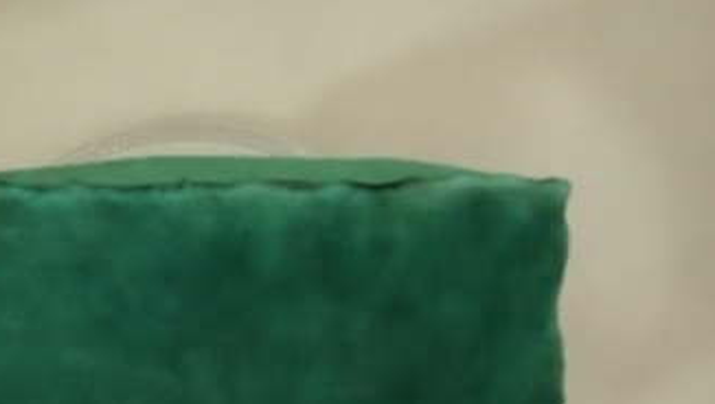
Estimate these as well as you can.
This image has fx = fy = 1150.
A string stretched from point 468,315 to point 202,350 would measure 2.2 centimeters.
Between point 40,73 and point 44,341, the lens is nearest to point 44,341.
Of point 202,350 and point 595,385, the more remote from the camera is point 595,385.
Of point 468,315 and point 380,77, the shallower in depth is point 468,315.
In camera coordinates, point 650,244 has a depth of 21.3 centimeters.
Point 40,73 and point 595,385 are 11.5 centimeters apart.
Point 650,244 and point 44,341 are 14.4 centimeters apart.
